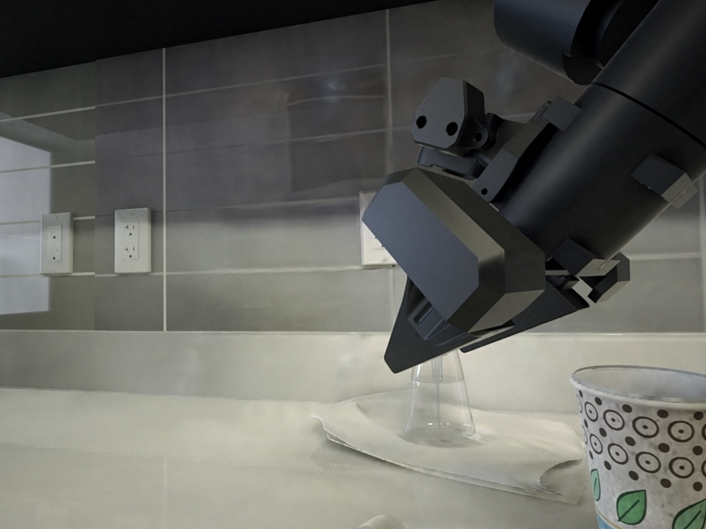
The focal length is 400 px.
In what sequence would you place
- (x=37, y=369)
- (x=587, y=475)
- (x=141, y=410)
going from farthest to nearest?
(x=37, y=369) > (x=141, y=410) > (x=587, y=475)

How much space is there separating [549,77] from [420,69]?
0.601ft

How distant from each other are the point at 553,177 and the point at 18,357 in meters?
0.942

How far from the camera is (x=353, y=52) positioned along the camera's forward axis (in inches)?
25.02

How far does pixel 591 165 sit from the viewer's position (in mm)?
157

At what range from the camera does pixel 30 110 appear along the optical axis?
78.3 centimetres

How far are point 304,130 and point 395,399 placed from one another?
0.436 m

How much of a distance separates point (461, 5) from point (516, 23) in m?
0.482

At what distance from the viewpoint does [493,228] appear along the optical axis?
13.2 centimetres

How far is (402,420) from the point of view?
519mm

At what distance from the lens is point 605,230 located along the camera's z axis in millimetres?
163

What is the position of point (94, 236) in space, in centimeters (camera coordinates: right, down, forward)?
(-47.0, -5.1, 73.3)

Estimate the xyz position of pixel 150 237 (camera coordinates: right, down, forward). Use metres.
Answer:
(-0.355, -0.047, 0.704)

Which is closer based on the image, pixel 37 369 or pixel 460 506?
pixel 460 506

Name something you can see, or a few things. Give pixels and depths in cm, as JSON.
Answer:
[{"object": "coffee pod", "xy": [396, 525], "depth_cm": 23.8}, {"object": "white cloth", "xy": [526, 458], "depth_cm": 38.5}, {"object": "clear soap dispenser", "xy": [440, 380], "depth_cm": 44.9}]

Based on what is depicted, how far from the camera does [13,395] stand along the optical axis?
0.693m

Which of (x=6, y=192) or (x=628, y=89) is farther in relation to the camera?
(x=6, y=192)

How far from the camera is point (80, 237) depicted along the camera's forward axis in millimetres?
745
